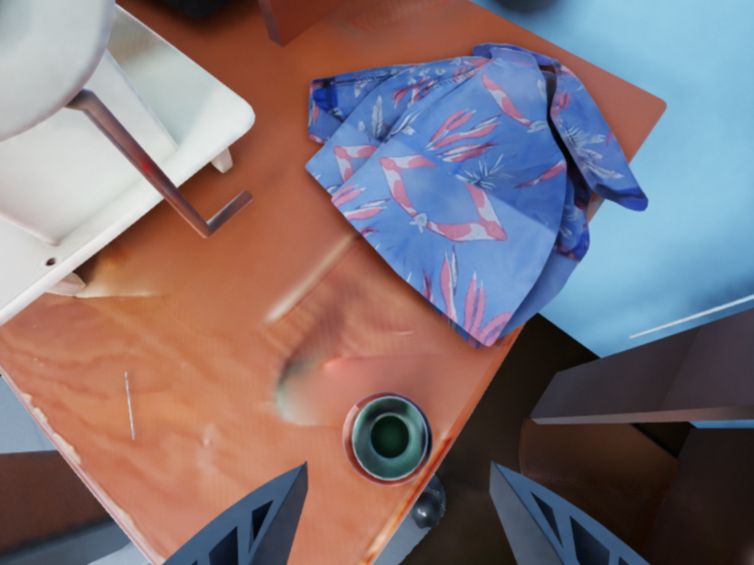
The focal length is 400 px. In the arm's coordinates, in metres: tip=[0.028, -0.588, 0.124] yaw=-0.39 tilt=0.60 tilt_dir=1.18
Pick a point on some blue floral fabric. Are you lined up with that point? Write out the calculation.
Blue floral fabric: at (454, 217)
Going straight down, the gripper lands at: (395, 446)
Gap right in the image ≈ 0.040 m
Gap up in the image ≈ 0.135 m
Image right, in the arm's axes = (cos(yaw), sin(yaw)) = (cos(-0.39), sin(-0.39)) = (0.925, -0.380)
Image up, in the arm's axes = (-sin(yaw), cos(yaw)) = (0.380, 0.925)
Move = gap right × image right + gap up × image up = 0.040 × (0.925, -0.380) + 0.135 × (0.380, 0.925) = (0.088, 0.110) m
Goal = tip + move = (0.028, -0.588) + (0.088, 0.110) = (0.116, -0.478) m
Distance to move = √(0.088² + 0.110²) = 0.141 m
Lined up (within 0.02 m)? 0.141 ≥ 0.02, so no
